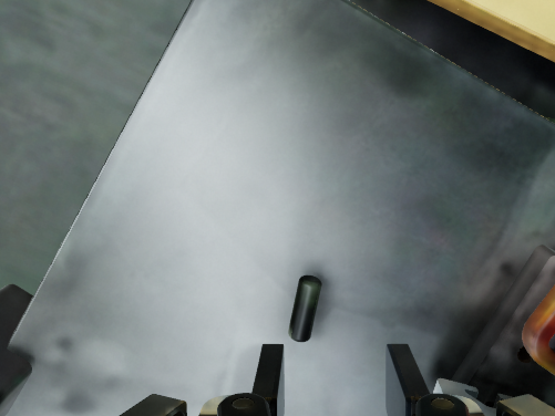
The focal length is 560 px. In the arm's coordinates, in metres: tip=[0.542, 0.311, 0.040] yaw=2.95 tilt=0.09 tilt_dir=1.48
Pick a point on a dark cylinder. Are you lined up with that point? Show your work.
Dark cylinder: pixel (300, 303)
Where the gripper would land: (328, 316)
Offset right in the image ≈ -0.010 m
Offset up in the image ≈ 0.009 m
Image right, in the arm's axes = (cos(yaw), sin(yaw)) = (cos(2.95), sin(2.95)) = (-0.982, 0.190)
Image up, in the arm's axes = (-sin(yaw), cos(yaw)) = (-0.190, -0.982)
Move = offset right × image right + offset up × image up = -0.010 × (-0.982, 0.190) + 0.009 × (-0.190, -0.982) = (0.008, -0.011) m
Goal = tip + move = (0.542, 0.311) + (0.008, -0.011) = (0.550, 0.300) m
Length of the move = √(0.008² + (-0.011)²) = 0.014 m
Lined up (within 0.02 m)? 0.014 < 0.02, so yes
